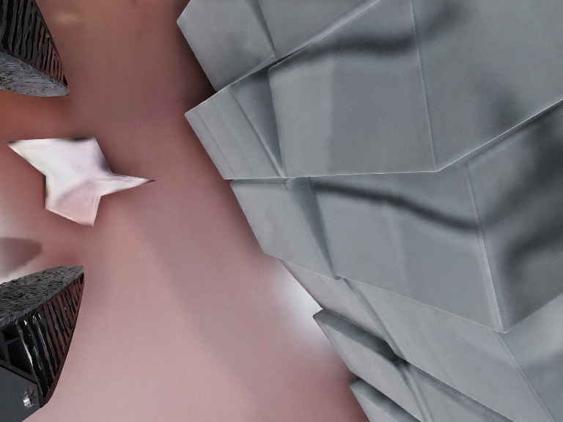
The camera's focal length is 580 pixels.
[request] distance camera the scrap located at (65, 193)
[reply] 210mm
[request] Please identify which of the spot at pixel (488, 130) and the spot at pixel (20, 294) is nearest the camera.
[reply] the spot at pixel (488, 130)
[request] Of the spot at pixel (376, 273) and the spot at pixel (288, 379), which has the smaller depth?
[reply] the spot at pixel (376, 273)
